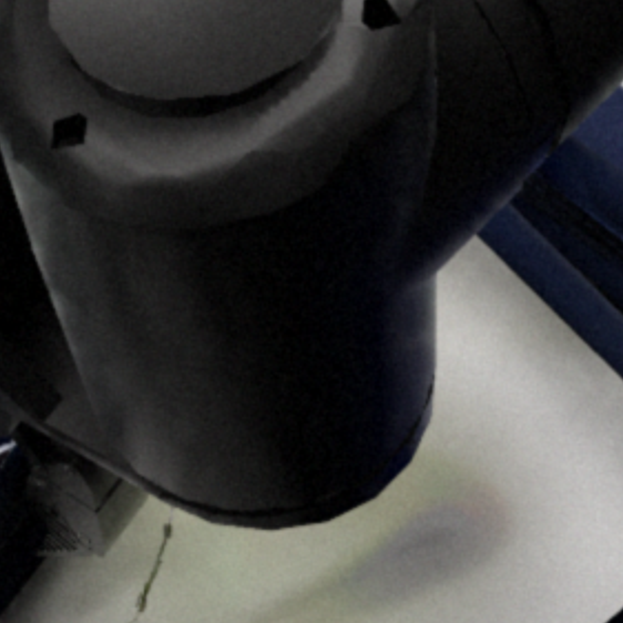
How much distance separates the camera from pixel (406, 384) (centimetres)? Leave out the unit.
33.7
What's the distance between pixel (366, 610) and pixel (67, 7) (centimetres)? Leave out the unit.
35.1
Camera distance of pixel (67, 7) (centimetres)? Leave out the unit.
27.1
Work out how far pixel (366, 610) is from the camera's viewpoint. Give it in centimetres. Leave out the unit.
58.1
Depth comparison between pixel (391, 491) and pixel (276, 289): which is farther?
pixel (391, 491)
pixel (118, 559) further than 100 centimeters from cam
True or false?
False.
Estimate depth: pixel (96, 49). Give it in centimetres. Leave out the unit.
26.6
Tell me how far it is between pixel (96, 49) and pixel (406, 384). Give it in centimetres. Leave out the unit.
10.5
